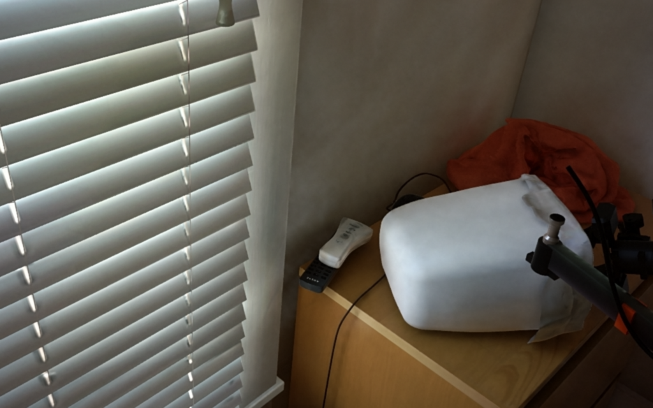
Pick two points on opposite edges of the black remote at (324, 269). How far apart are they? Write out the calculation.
True span ≈ 4.9 cm
Edges: (312, 260), (334, 276)
Apparent span = √((334 - 312)² + (276 - 260)²) = 27 px
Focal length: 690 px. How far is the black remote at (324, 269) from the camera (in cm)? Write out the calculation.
Distance from the camera = focal length · true span / apparent span = 690 · 4.9 / 27 = 125.2 cm
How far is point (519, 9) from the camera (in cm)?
161.6
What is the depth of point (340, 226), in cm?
132.3
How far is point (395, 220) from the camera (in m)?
1.195
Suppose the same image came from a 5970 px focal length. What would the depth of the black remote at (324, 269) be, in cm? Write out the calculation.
Distance from the camera = focal length · true span / apparent span = 5970 · 4.9 / 27 = 1083.4 cm
